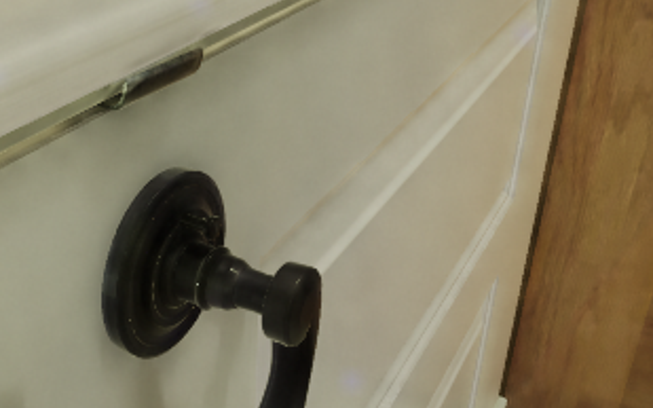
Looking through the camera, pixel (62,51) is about 17.8 centimetres away.
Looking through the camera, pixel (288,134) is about 34.2 centimetres away.
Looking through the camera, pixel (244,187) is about 31.5 centimetres away.
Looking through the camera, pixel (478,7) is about 59.1 centimetres away.
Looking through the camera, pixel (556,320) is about 127.1 centimetres away.
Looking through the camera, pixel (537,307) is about 127.4 centimetres away.
